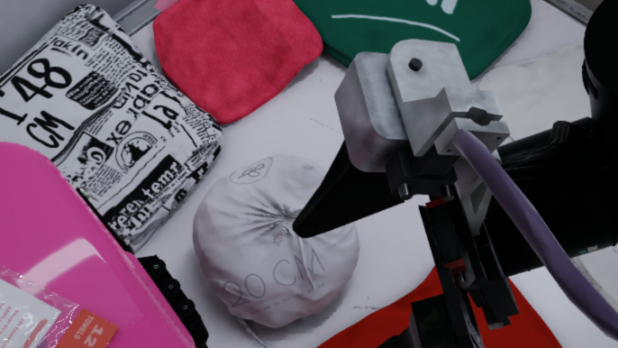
The distance of the pink folded cloth @ 214,61 from the white drawstring pouch @ 248,252 is about 29.3 centimeters.
Along the camera's viewing axis, the pink folded cloth @ 214,61 is 93.4 centimeters out.
Measured from the camera, the white drawstring pouch @ 248,252 is 73.0 centimeters away.
